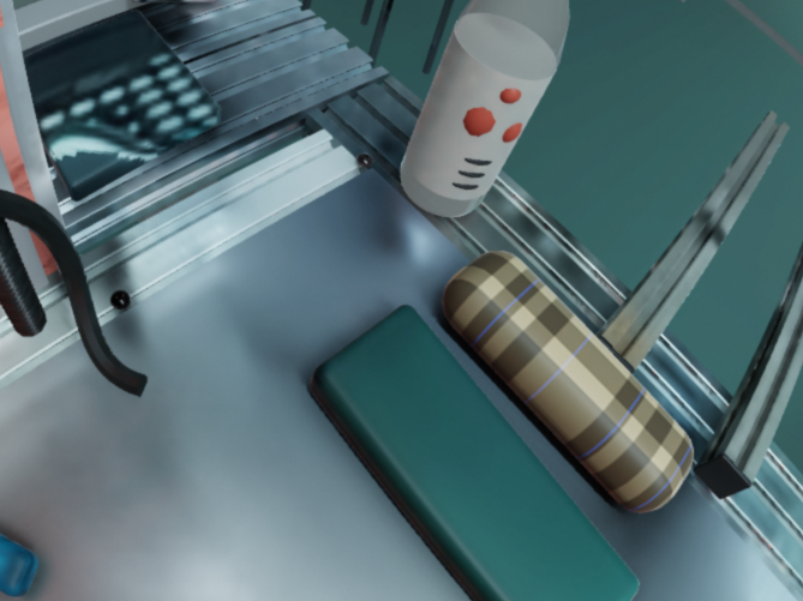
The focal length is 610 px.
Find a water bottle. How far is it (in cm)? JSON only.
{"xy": [533, 5], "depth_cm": 26.8}
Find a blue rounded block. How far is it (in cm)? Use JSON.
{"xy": [12, 576], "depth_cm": 20.5}
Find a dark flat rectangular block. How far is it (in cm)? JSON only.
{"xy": [112, 95], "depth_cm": 36.9}
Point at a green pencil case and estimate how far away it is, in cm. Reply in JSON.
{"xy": [389, 368], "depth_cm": 29.8}
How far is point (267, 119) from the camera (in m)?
0.412
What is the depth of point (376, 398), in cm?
28.7
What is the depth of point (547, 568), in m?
0.257
